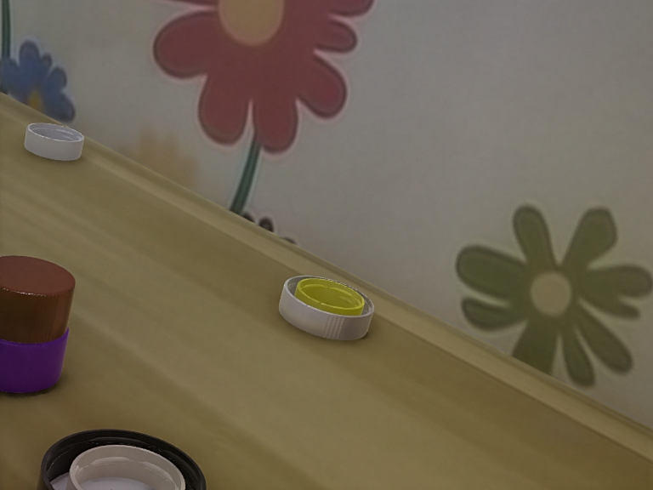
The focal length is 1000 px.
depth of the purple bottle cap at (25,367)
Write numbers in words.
three hundred five millimetres
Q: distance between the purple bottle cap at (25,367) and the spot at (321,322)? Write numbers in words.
one hundred thirty-six millimetres
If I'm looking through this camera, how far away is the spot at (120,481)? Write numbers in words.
two hundred seventy-five millimetres
